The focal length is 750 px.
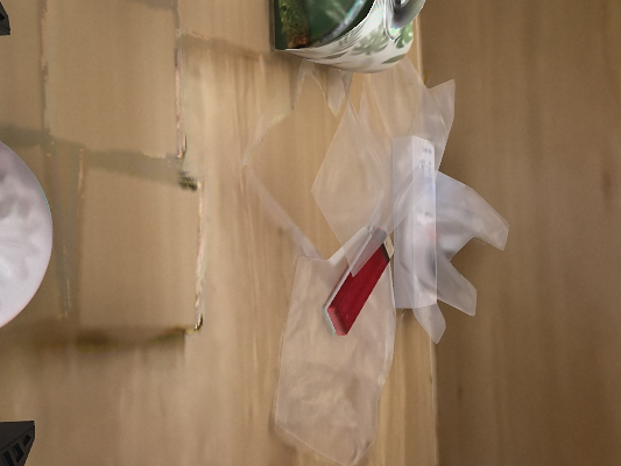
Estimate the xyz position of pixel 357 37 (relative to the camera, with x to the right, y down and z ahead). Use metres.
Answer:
(0.024, -0.099, 0.384)

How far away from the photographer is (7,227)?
248 millimetres

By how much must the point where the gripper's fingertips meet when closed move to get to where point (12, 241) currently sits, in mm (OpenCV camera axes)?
(-15, 4, 47)

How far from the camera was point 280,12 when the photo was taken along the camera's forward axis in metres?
0.398

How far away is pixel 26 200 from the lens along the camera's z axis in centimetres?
25.1

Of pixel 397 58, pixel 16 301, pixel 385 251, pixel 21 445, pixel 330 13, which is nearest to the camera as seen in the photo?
pixel 21 445

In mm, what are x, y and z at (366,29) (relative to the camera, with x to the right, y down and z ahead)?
(28, -103, 382)

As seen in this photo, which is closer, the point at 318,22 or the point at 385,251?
the point at 318,22

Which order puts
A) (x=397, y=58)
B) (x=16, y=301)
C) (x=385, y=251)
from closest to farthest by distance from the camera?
(x=16, y=301)
(x=397, y=58)
(x=385, y=251)

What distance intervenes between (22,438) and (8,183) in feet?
0.319

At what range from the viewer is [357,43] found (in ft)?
1.279

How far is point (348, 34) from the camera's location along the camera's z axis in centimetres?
37.7

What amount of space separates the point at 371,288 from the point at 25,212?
0.252m

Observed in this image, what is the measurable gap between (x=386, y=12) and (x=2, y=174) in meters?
0.220

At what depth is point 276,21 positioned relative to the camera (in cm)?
40.1

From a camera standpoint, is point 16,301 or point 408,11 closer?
point 16,301

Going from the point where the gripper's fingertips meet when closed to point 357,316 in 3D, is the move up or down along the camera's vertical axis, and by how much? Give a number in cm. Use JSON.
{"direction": "down", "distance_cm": 5.0}

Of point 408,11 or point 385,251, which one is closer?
point 408,11

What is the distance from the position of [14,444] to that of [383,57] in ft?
1.000

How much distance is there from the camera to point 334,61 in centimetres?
41.3

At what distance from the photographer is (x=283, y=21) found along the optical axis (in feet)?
1.299

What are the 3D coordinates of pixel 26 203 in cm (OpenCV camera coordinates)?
(-9.4, -1.0, 25.1)

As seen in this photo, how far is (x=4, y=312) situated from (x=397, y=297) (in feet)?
1.021

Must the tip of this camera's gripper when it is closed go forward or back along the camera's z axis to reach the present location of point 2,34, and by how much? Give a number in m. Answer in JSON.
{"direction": "back", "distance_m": 0.021}

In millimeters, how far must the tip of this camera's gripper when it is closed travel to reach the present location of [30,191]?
54

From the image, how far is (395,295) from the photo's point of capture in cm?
51.2
